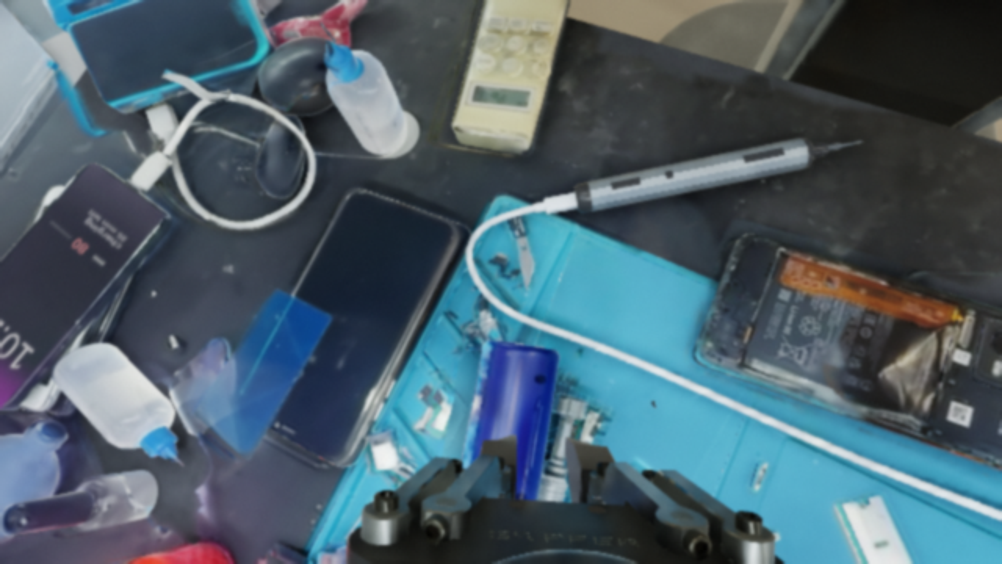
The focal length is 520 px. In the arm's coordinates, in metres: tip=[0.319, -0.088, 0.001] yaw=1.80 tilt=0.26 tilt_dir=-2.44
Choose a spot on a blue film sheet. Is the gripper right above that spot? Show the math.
Blue film sheet: at (277, 328)
Spot straight below the gripper: (545, 439)
Offset right in the picture ≈ -0.157 m
Offset up in the picture ≈ 0.052 m
Picture right, in the arm's axes = (cos(yaw), sin(yaw)) = (cos(1.80), sin(1.80)) = (-0.227, 0.974)
Picture up, in the arm's axes = (-sin(yaw), cos(yaw)) = (-0.974, -0.227)
Move = offset right · picture right + offset up · picture up = -0.157 · (-0.227, 0.974) + 0.052 · (-0.974, -0.227) = (-0.015, -0.165) m
New position = tip + move = (0.319, -0.088) + (-0.015, -0.165) = (0.304, -0.253) m
Length of the move = √((-0.015)² + (-0.165)²) = 0.166 m
Lined up (within 0.02 m)? 0.166 ≥ 0.02, so no
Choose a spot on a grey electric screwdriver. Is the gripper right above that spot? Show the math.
Grey electric screwdriver: at (742, 169)
Spot straight below the gripper: (545, 439)
Offset right in the picture ≈ 0.102 m
Offset up in the picture ≈ 0.147 m
Picture right, in the arm's axes = (cos(yaw), sin(yaw)) = (cos(1.80), sin(1.80)) = (-0.227, 0.974)
Picture up, in the arm's axes = (-sin(yaw), cos(yaw)) = (-0.974, -0.227)
Move = offset right · picture right + offset up · picture up = 0.102 · (-0.227, 0.974) + 0.147 · (-0.974, -0.227) = (-0.166, 0.066) m
New position = tip + move = (0.319, -0.088) + (-0.166, 0.066) = (0.153, -0.022) m
Length of the move = √((-0.166)² + 0.066²) = 0.179 m
Lined up (within 0.02 m)? 0.179 ≥ 0.02, so no
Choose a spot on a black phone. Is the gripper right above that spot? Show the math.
Black phone: at (401, 256)
Spot straight below the gripper: (545, 439)
Offset right in the picture ≈ -0.088 m
Offset up in the picture ≈ 0.098 m
Picture right, in the arm's axes = (cos(yaw), sin(yaw)) = (cos(1.80), sin(1.80)) = (-0.227, 0.974)
Picture up, in the arm's axes = (-sin(yaw), cos(yaw)) = (-0.974, -0.227)
Move = offset right · picture right + offset up · picture up = -0.088 · (-0.227, 0.974) + 0.098 · (-0.974, -0.227) = (-0.075, -0.108) m
New position = tip + move = (0.319, -0.088) + (-0.075, -0.108) = (0.244, -0.196) m
Length of the move = √((-0.075)² + (-0.108)²) = 0.131 m
Lined up (within 0.02 m)? 0.131 ≥ 0.02, so no
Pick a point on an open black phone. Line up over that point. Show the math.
Open black phone: at (921, 381)
Spot straight below the gripper: (545, 439)
Offset right in the picture ≈ 0.179 m
Offset up in the picture ≈ 0.037 m
Picture right, in the arm's axes = (cos(yaw), sin(yaw)) = (cos(1.80), sin(1.80)) = (-0.227, 0.974)
Picture up, in the arm's axes = (-sin(yaw), cos(yaw)) = (-0.974, -0.227)
Move = offset right · picture right + offset up · picture up = 0.179 · (-0.227, 0.974) + 0.037 · (-0.974, -0.227) = (-0.077, 0.166) m
New position = tip + move = (0.319, -0.088) + (-0.077, 0.166) = (0.242, 0.078) m
Length of the move = √((-0.077)² + 0.166²) = 0.183 m
Lined up to begin with (within 0.02 m)? 0.183 ≥ 0.02, so no
